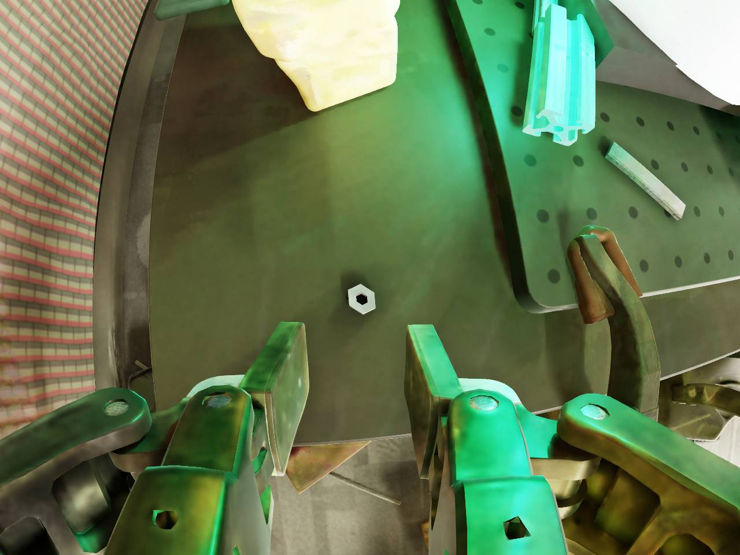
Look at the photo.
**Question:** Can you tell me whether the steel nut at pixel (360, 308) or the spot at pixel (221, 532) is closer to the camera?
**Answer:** the spot at pixel (221, 532)

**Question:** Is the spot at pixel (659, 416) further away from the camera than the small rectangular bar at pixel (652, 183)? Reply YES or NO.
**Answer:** YES

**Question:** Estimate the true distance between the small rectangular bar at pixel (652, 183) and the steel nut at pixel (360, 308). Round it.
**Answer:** 6 inches

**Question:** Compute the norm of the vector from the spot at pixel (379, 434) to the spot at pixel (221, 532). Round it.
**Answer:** 5 inches

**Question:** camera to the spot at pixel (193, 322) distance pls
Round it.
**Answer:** 6 inches

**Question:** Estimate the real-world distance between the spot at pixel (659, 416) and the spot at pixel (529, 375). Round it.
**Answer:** 32 inches

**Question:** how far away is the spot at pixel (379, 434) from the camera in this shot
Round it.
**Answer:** 6 inches

